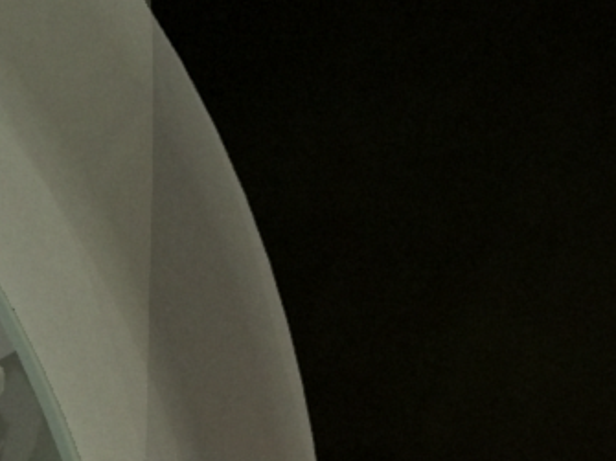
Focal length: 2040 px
### How far away from the viewer does the spot at pixel (282, 199) sit (m)?
0.230

### Camera-to-spot at pixel (512, 456) range (m)?
0.247

### Depth to the spot at pixel (341, 103), please. Answer in m.
0.221

### Camera distance of the spot at pixel (556, 309) (m)?
0.233

### Distance of the spot at pixel (521, 85) from the lens (m)?
0.216

### How far apart, point to point, are the spot at pixel (282, 199) and the spot at pixel (341, 103) (m)?
0.015

### Estimate the distance from the camera to the spot at pixel (451, 96). Answer in m.
0.218

### From the camera, how far is the spot at pixel (394, 351) (m)?
0.241

